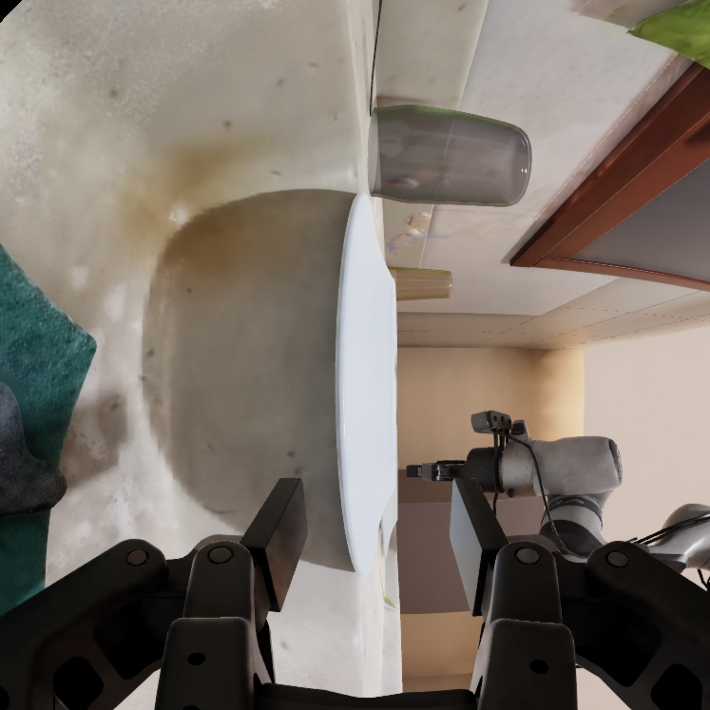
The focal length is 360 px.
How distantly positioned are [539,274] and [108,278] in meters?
0.817

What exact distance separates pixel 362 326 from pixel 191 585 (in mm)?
118

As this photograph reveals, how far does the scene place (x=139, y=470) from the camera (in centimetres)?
14.6

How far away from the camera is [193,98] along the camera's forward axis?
0.375ft

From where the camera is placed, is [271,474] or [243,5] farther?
[271,474]

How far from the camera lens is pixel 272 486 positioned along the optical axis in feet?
0.604

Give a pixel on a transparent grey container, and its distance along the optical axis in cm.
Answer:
[413, 162], 22.2 cm

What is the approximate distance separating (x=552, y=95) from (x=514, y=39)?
76mm

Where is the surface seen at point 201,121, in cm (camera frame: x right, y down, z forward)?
(-7.0, -10.4, 12.9)

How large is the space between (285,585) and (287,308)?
144 mm

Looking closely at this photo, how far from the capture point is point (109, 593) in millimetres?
45

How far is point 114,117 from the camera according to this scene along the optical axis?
0.101 m

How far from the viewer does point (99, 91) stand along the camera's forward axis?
85mm

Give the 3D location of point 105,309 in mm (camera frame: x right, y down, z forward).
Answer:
(-108, -21, 130)

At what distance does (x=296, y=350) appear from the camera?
195mm

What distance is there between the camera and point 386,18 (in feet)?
0.533

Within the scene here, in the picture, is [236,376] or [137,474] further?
[236,376]
